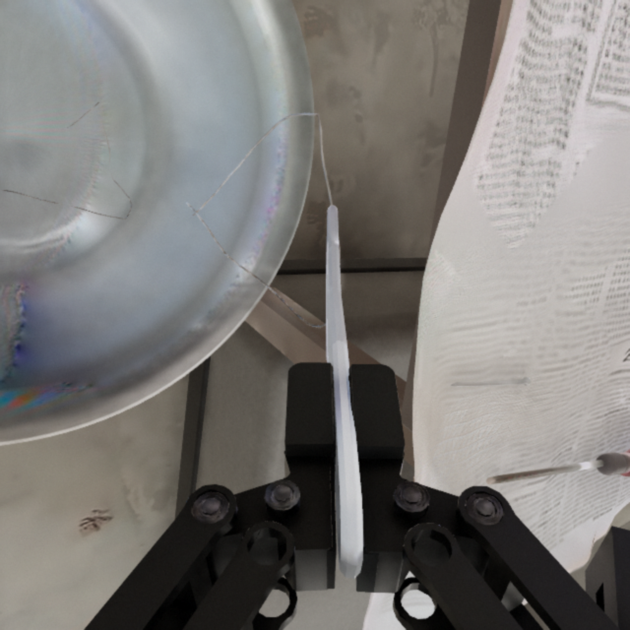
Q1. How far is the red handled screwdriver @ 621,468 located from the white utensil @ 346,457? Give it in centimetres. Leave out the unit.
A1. 32.8

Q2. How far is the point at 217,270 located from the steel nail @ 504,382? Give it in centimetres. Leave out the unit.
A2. 24.4

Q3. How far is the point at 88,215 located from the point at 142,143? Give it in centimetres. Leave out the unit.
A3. 6.6

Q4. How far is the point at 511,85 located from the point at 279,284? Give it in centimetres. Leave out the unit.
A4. 51.7

